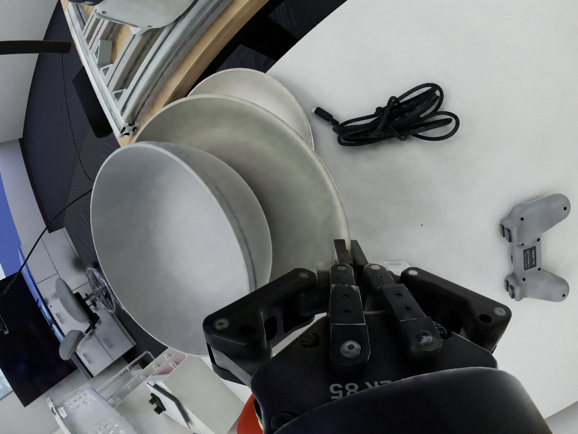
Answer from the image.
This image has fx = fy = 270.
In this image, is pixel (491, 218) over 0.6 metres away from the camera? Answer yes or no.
no
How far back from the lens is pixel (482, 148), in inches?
10 inches
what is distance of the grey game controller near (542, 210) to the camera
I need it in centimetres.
20 centimetres
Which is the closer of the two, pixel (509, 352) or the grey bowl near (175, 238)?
the grey bowl near (175, 238)
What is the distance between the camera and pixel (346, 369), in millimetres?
65 millimetres
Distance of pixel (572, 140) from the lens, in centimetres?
18 centimetres
